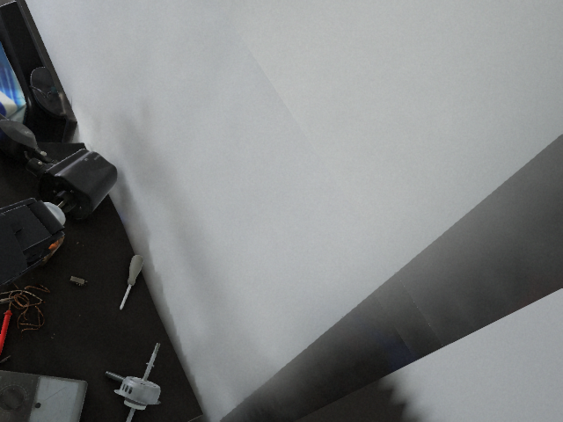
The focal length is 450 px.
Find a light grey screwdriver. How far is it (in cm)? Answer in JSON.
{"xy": [136, 268], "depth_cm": 103.2}
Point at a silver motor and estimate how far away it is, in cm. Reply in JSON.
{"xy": [150, 390], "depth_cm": 83.7}
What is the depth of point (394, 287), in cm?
56.7
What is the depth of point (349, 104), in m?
0.577
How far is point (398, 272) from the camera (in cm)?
56.0
